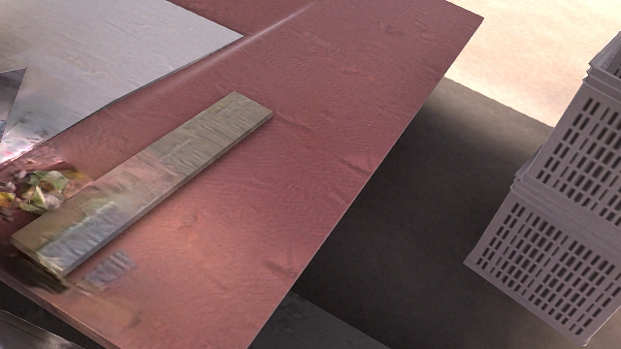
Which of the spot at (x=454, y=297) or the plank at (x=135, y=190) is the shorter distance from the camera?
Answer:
plank at (x=135, y=190)
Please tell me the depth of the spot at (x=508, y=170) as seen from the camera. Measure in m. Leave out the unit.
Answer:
2.01
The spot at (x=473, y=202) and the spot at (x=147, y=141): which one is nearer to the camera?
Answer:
spot at (x=147, y=141)
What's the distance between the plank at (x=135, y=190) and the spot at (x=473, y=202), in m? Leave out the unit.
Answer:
1.16
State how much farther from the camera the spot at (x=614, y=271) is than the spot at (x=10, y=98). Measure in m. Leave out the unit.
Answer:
0.28
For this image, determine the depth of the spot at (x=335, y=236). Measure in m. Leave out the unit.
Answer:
1.54
